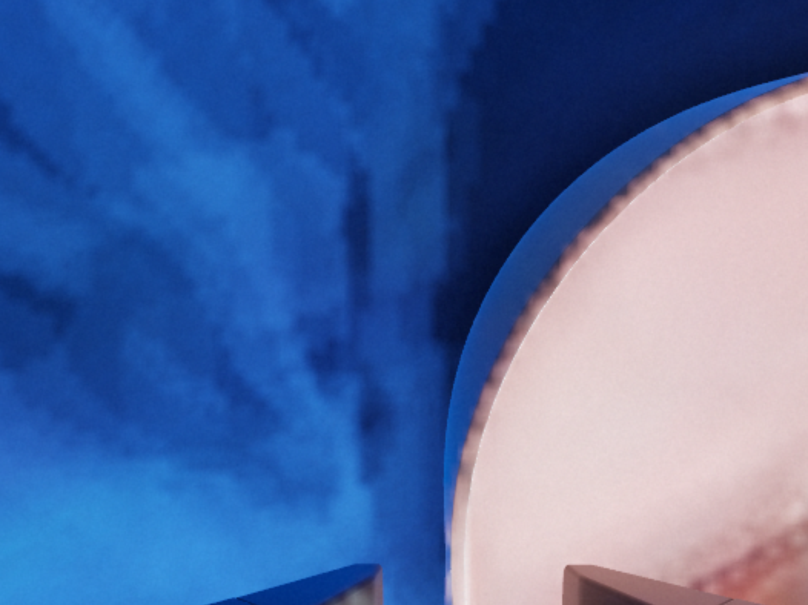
Input: What is the lateral distance, with direction, from the gripper tips to pixel (539, 444)? A rough figure will do.
Output: 1 cm to the right
Input: Is pixel (564, 321) less than 1.9 cm from the gripper's fingertips?
Output: no
Input: How much further along its pointing direction must the tool tip go to reach the level of pixel (539, 444)? A rough figure will do.
Output: 2 cm
Input: Up or down, going by the wrist camera, to point the end effector at pixel (539, 444)?
Output: up
